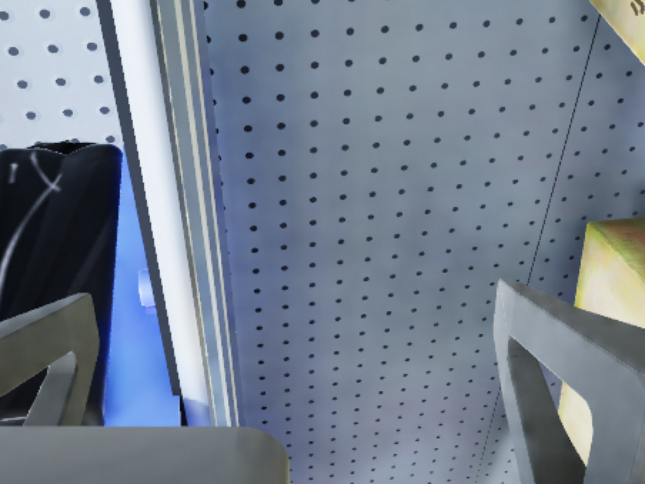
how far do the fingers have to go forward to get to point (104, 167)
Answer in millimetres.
259 millimetres
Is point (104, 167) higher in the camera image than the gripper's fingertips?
Yes
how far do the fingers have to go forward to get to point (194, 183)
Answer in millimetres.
178 millimetres
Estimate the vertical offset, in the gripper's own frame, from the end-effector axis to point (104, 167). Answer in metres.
Down 0.07 metres
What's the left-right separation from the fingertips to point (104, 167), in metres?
Left 0.12 metres
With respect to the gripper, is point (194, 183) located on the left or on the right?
Left
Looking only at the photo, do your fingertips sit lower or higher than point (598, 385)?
Higher
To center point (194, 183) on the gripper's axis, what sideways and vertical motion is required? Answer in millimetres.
Left 56 millimetres, down 48 millimetres
